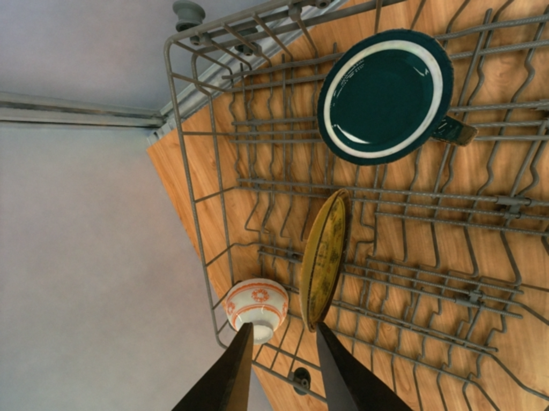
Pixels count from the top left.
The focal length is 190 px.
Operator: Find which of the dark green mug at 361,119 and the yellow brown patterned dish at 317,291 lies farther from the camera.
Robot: the yellow brown patterned dish
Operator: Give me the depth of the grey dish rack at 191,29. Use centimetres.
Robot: 16.7 cm
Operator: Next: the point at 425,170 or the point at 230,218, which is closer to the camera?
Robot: the point at 425,170
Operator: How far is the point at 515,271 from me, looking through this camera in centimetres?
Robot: 17.1 cm
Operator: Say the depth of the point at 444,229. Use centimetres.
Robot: 22.0 cm
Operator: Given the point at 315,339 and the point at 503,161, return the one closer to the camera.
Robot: the point at 503,161
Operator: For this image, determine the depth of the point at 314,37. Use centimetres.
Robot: 21.2 cm
